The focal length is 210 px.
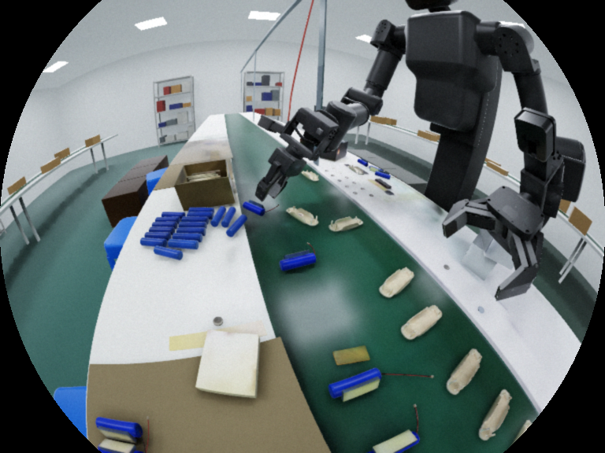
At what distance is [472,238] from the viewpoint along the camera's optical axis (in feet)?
1.568

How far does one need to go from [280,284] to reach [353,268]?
14.1cm

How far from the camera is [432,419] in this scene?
0.147 meters

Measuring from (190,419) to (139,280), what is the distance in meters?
0.262

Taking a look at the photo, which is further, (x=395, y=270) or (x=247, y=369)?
(x=395, y=270)

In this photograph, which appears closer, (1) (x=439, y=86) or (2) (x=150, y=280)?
(2) (x=150, y=280)

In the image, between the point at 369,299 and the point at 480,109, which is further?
the point at 480,109

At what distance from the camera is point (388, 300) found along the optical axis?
323 millimetres

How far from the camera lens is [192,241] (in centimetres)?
37.3

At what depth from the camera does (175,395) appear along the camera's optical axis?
6.19 inches

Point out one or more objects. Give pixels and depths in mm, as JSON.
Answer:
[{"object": "grey metal post", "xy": [321, 70], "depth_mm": 626}]

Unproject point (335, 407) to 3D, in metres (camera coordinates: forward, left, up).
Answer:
(0.180, -0.039, -0.216)

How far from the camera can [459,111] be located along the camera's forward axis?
1.263ft

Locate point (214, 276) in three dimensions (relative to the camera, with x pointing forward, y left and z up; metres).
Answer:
(0.331, 0.151, -0.086)

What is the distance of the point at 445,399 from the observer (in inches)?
6.57

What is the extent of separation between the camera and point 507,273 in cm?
35.4

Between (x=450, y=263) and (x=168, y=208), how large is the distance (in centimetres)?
73.5

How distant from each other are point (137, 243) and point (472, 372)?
0.691 m
